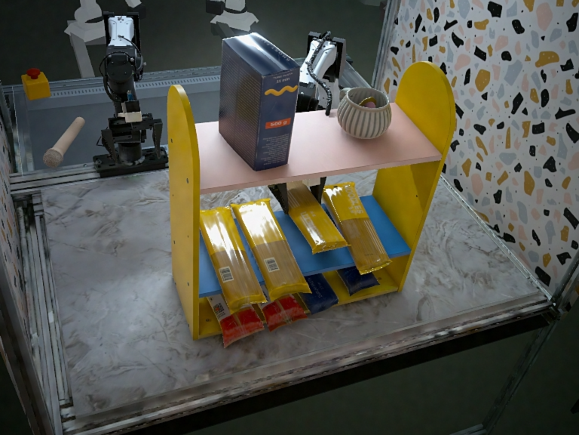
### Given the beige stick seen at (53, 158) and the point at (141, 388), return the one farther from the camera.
The farther one is the beige stick seen at (53, 158).

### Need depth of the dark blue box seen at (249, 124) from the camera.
Depth: 1.06 m.

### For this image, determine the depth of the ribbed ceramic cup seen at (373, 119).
The depth is 1.17 m.

